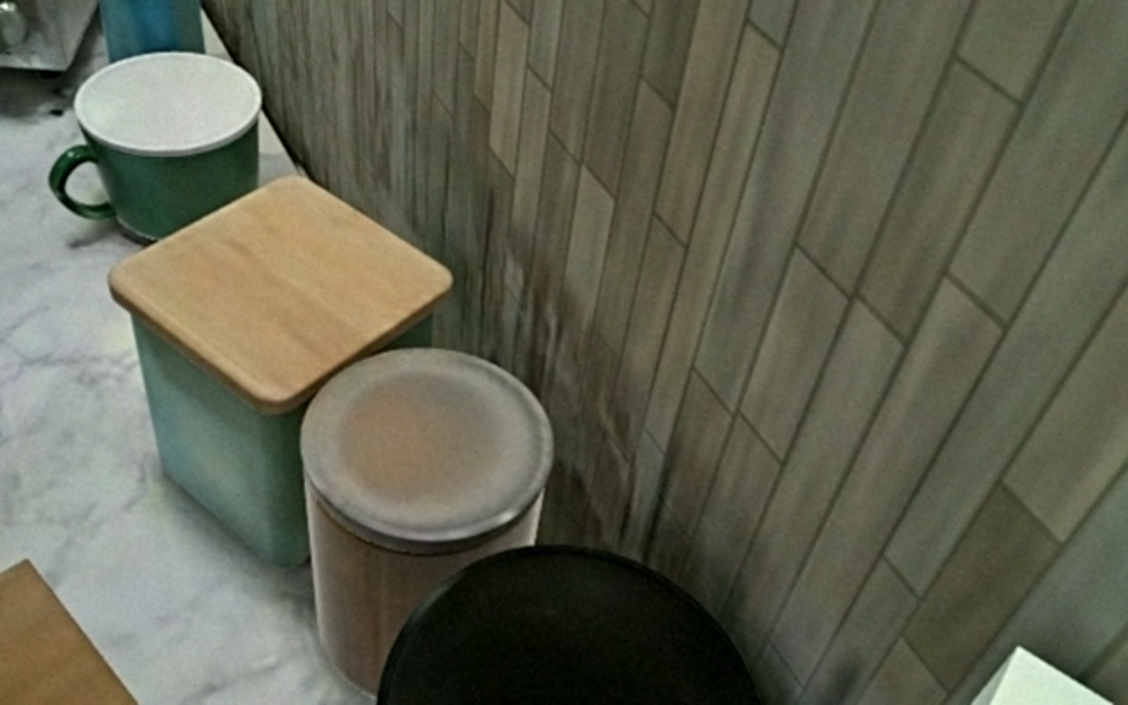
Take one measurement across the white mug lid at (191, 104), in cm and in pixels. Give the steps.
Physical size ≈ 11.3 cm
Edge pixels: (74, 104), (260, 104)
Size in pixels = 260 - 74 = 186 px
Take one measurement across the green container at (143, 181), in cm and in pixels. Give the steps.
Physical size ≈ 12.7 cm
Edge pixels: (49, 186), (258, 176)
Size in pixels = √((258 - 49)² + (186 - 176)²) = 209 px
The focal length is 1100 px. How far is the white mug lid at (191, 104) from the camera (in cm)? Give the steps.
Distance = focal length · physical size / size in pixels = 1100 · 11.3 / 186 = 66.8 cm
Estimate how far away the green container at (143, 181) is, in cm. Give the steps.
Distance = focal length · physical size / size in pixels = 1100 · 12.7 / 209 = 66.8 cm
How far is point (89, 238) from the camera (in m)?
0.73
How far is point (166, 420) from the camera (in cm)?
56.2
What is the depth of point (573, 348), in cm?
48.5
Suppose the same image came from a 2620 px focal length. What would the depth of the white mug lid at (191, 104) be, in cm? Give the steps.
Distance = focal length · physical size / size in pixels = 2620 · 11.3 / 186 = 159.2 cm
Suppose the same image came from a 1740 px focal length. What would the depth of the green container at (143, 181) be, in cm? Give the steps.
Distance = focal length · physical size / size in pixels = 1740 · 12.7 / 209 = 105.7 cm
